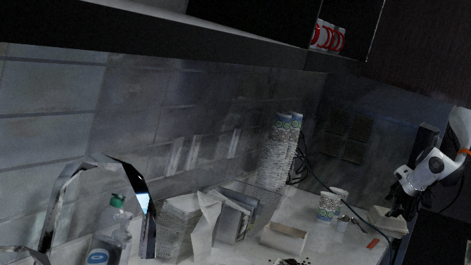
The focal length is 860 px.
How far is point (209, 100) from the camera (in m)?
2.619
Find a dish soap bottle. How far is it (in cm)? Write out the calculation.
Position in the image: (105, 235)
Edge pixels: (91, 238), (122, 246)
Size in pixels = √((122 − 91)² + (246 − 238)²) = 32 px
Real size ≈ 7.6 cm
Depth = focal length × real size ÷ size in pixels = 860 × 7.6 ÷ 32 = 204.2 cm
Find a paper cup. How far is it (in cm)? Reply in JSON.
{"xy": [325, 209], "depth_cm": 343.3}
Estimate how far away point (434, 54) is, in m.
3.059
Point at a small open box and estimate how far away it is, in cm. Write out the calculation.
Position in the image: (282, 233)
Edge pixels: (262, 231), (304, 244)
Size in pixels = √((304 − 262)² + (244 − 231)²) = 44 px
Real size ≈ 14.2 cm
Depth = focal length × real size ÷ size in pixels = 860 × 14.2 ÷ 44 = 277.5 cm
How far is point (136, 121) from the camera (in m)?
2.103
